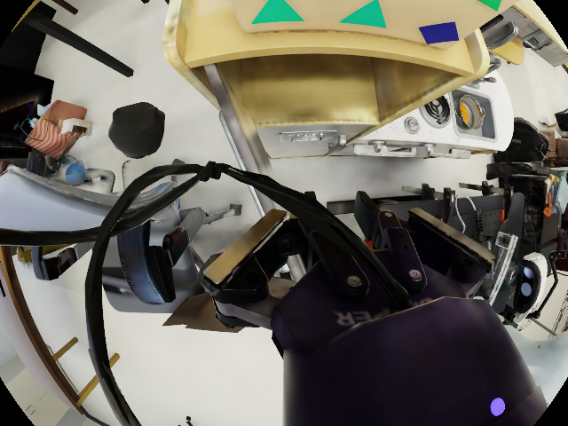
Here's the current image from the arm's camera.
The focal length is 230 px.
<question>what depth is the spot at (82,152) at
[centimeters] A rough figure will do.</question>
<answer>The depth is 112 cm.</answer>
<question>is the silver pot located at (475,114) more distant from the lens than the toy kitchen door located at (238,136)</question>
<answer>yes</answer>
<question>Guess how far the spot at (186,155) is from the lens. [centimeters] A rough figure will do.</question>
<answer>Approximately 113 cm.</answer>
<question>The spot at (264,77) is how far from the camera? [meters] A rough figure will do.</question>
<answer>Estimated at 0.37 m.</answer>
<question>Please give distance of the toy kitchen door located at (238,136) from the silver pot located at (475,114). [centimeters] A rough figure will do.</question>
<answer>Looks like 91 cm.</answer>
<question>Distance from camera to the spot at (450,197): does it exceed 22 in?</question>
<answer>no</answer>
